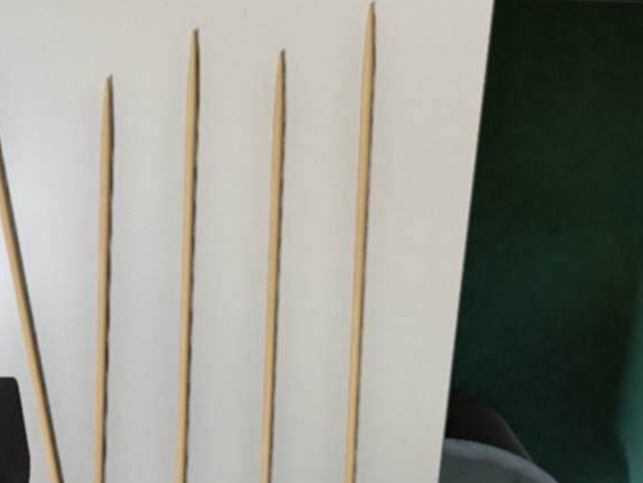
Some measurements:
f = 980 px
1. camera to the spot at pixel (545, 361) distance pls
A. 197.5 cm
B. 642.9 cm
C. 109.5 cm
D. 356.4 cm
C
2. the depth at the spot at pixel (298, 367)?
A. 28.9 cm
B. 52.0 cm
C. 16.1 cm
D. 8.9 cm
A
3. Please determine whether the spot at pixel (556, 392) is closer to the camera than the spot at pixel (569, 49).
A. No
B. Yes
A
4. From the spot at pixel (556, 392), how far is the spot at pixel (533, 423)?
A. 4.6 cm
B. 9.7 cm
A
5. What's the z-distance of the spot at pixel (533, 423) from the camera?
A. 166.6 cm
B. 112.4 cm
B
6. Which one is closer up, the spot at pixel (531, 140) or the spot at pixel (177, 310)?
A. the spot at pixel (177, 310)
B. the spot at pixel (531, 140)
A
